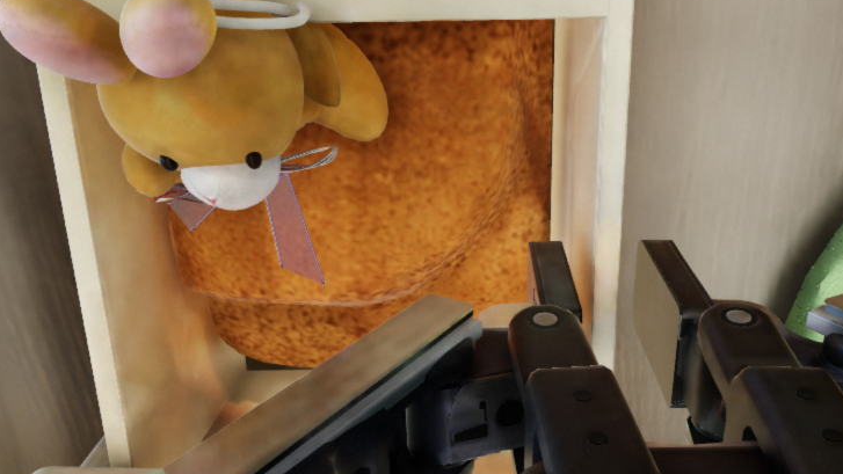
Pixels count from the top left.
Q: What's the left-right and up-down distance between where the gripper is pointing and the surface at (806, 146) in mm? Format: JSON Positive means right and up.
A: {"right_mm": 79, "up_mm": 11}
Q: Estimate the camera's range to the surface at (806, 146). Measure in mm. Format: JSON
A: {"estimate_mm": 237}
